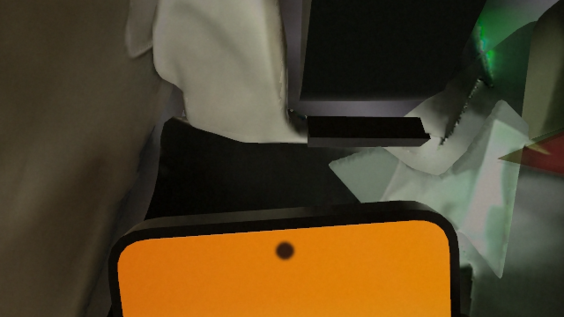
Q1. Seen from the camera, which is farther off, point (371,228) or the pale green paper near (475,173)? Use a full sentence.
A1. Of point (371,228) and the pale green paper near (475,173), the camera is farther from the pale green paper near (475,173).

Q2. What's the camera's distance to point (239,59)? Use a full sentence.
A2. The image puts point (239,59) at a depth of 0.165 meters.

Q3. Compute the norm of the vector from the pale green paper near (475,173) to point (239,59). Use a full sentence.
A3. The direct distance between the pale green paper near (475,173) and point (239,59) works out to 0.107 meters.

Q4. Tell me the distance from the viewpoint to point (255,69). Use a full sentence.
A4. The z-distance from the camera to point (255,69) is 0.167 meters.

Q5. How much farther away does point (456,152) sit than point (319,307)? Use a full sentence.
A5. In this image, point (456,152) is behind point (319,307) by roughly 0.091 meters.

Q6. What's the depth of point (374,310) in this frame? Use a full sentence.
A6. From the lens, point (374,310) is about 0.095 meters away.

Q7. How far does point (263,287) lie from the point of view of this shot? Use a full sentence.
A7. The scene depth at point (263,287) is 0.094 meters.

